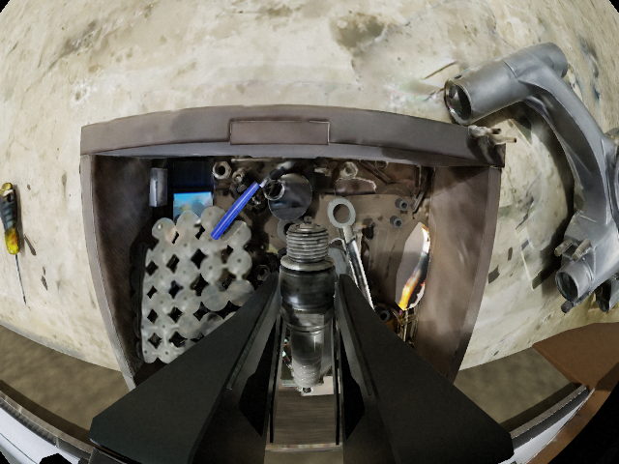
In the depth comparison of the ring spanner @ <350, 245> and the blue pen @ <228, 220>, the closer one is the blue pen.
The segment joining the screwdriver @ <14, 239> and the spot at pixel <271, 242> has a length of 42 cm.
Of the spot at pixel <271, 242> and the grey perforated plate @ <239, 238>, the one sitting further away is the spot at pixel <271, 242>.
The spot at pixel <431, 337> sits 22 cm from the camera.
